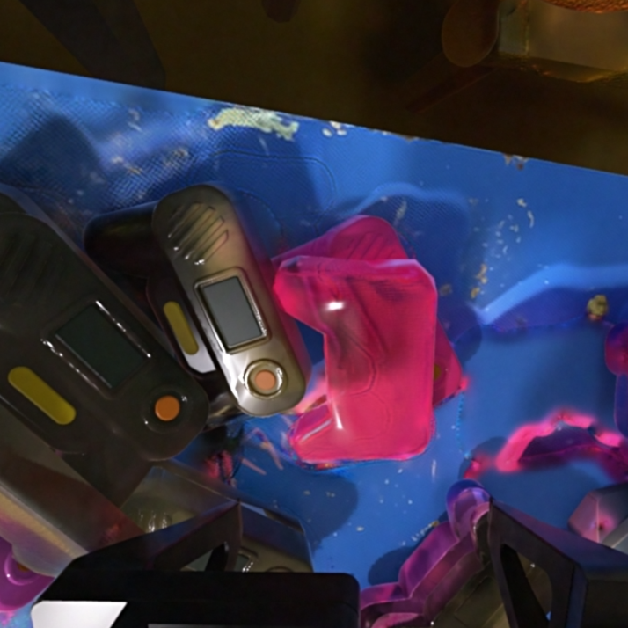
1. How far off is pixel column 59, row 427 from whoever took this picture? Reply in plain English.
Approximately 182 mm.
2. Check whether pixel column 260, row 506 lies at a greater depth than pixel column 123, row 451.
yes
3. What's the z-distance of pixel column 172, row 406 from the camera? Reply in plain English.
Estimated at 205 mm.
4. Next: depth of pixel column 284, row 406 minus depth of pixel column 140, row 429. Reply in plain English.
Something like 34 mm.
5. Is the separation between pixel column 176, row 431 and the camera under 300 mm?
yes
